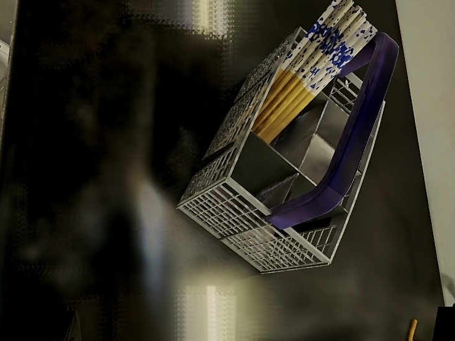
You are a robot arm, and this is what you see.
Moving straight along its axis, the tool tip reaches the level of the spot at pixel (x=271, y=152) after 0.39 m.
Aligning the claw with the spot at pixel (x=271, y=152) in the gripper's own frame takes 0.03 m to the right and 0.13 m down.
